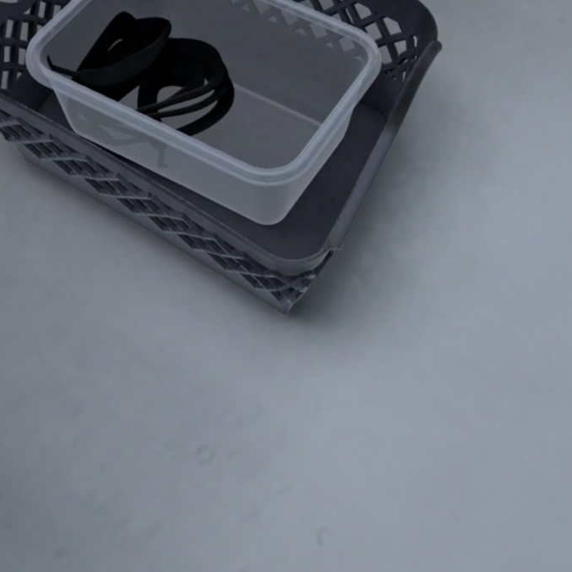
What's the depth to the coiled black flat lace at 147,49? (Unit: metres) 0.444 metres
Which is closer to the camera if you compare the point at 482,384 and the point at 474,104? The point at 482,384
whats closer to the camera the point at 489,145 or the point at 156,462 The point at 156,462
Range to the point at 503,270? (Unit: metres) 0.421 metres
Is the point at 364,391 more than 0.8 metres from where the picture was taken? No
